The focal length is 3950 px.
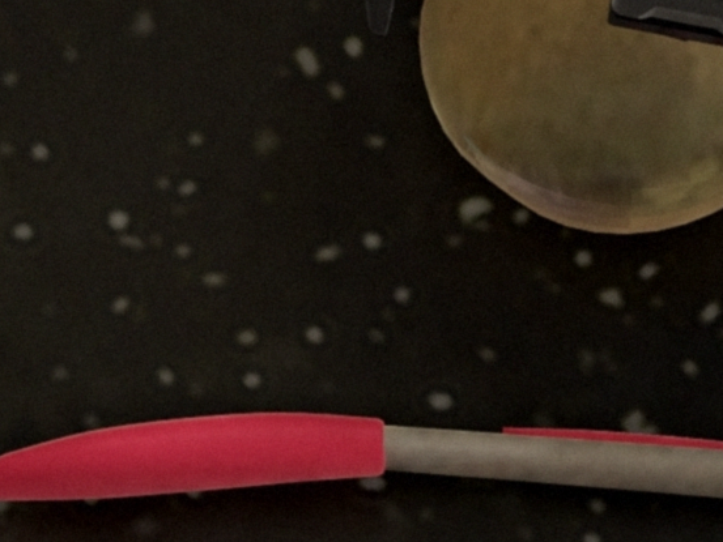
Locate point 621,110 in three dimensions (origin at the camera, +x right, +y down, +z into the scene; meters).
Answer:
(0.051, -0.031, 0.768)

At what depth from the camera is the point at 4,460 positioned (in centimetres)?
78.0

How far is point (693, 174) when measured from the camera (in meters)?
0.777

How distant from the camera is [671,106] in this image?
0.768m

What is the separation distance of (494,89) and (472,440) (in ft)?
0.229

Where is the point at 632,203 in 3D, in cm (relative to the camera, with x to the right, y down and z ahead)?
(5.4, -1.3, 78.1)

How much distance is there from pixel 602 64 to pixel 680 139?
0.070ft

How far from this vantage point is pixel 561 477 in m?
0.789

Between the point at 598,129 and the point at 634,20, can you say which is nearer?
the point at 634,20

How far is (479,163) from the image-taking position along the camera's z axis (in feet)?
2.597

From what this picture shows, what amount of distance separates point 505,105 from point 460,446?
6.8 cm

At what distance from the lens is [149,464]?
0.780m

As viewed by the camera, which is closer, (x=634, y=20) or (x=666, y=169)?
(x=634, y=20)

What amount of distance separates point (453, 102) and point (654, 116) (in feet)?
0.142

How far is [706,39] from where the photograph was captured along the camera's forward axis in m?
0.667

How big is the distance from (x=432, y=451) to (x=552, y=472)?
2.5cm

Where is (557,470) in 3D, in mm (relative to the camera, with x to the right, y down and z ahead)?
(39, 40, 786)

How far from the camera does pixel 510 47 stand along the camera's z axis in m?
0.773

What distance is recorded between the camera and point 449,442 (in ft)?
2.566
